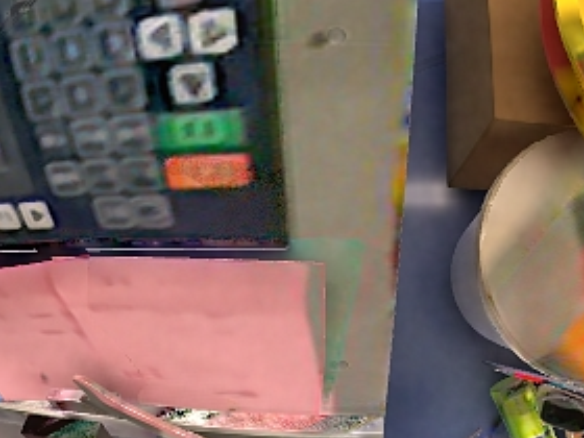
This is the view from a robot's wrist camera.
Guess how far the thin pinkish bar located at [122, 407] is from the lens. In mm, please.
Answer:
167 mm from the camera.
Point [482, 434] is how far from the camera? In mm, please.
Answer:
267 mm, roughly.
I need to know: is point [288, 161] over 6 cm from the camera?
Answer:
Yes.
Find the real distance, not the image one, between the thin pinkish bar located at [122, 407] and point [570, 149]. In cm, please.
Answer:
It comes to 18.8 cm.
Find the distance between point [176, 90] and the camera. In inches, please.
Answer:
About 4.4 in.
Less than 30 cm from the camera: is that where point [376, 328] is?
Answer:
Yes.
